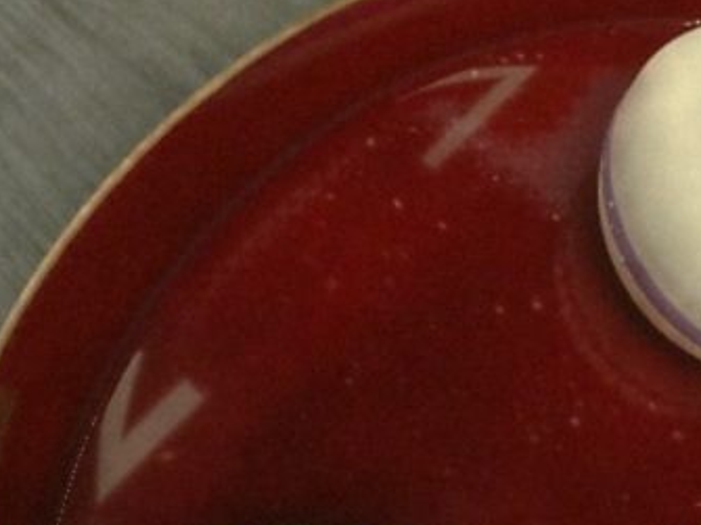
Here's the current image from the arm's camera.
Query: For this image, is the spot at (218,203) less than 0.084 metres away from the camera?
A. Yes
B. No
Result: B
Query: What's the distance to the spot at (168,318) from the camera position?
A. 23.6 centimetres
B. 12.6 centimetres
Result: B
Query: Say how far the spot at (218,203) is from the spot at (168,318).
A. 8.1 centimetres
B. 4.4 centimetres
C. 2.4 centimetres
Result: C
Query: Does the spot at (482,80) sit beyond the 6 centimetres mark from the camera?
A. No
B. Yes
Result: B
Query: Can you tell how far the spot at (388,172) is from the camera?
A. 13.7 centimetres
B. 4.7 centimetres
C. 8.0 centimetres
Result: A
